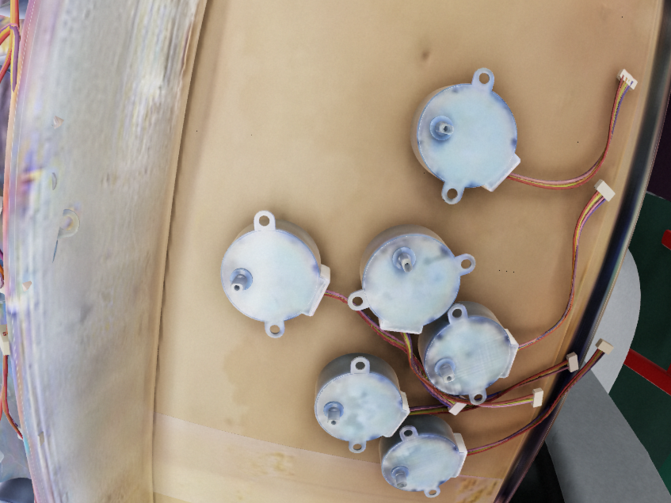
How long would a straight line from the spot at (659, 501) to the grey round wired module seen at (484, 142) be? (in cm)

37.7 cm.

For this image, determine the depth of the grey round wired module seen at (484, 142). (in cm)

15.7 cm.

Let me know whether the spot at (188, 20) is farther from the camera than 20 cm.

Nope.

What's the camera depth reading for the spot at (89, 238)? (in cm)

12.7 cm.

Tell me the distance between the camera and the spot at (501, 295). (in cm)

19.3 cm.

